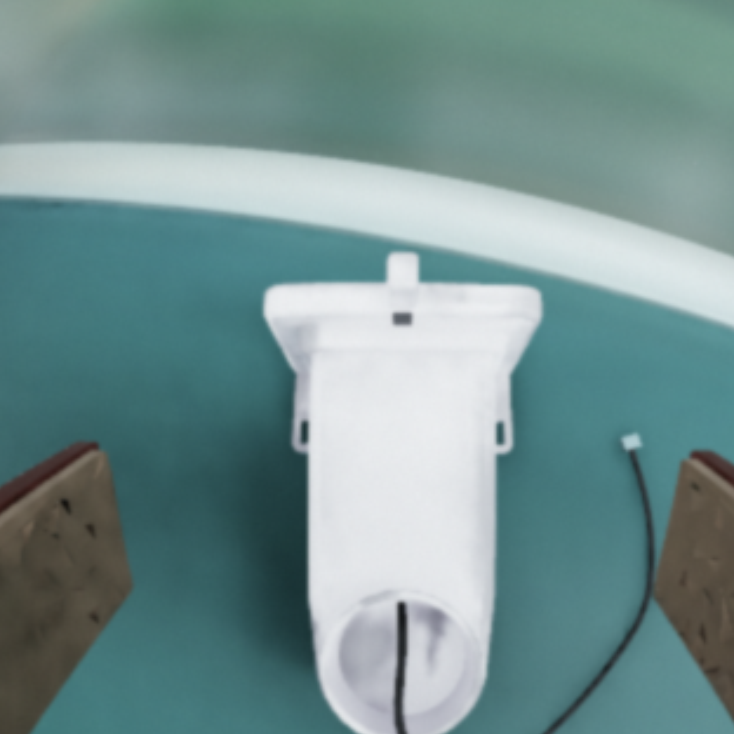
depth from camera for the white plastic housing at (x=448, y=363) 17.4 centimeters.
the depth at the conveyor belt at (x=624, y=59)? 29.8 centimeters.
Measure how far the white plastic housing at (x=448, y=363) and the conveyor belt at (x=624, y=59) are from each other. 27.9 centimeters.
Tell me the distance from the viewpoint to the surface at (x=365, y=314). 16.9 centimeters.
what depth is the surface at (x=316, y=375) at 17.6 centimeters.
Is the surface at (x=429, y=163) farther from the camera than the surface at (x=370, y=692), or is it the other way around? The surface at (x=429, y=163).
